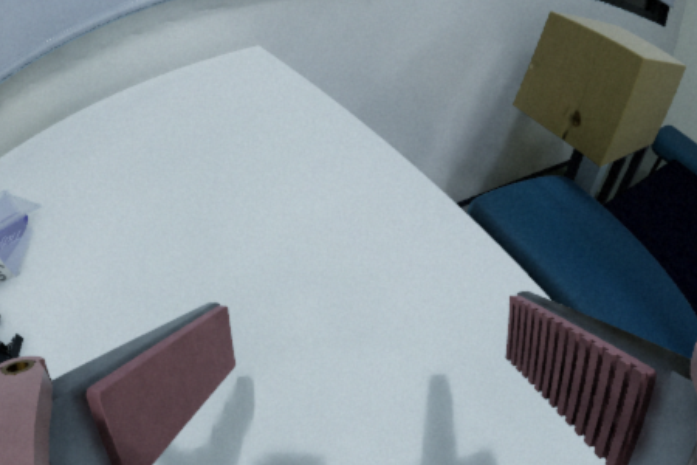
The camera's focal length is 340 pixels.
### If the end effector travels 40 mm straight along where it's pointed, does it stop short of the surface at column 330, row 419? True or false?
false

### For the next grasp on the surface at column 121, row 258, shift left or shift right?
To grasp the surface at column 121, row 258, the jaws have to slide left.

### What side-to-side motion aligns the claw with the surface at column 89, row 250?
The horizontal offset in the image from the tool tip to the surface at column 89, row 250 is 224 mm left.

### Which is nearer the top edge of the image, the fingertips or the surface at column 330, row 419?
The fingertips are nearer the top of the image than the surface at column 330, row 419.

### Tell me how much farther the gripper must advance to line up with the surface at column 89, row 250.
Measured along the approach axis, the fingertips are short of the surface at column 89, row 250 by 108 mm.

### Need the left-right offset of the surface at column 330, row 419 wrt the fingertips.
I need to move sideways to line up with the surface at column 330, row 419, and the move is 16 mm left.

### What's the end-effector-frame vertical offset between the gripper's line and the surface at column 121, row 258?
Measured in the wrist cam image, the surface at column 121, row 258's vertical distance from the end effector's aim line is 7 mm up.

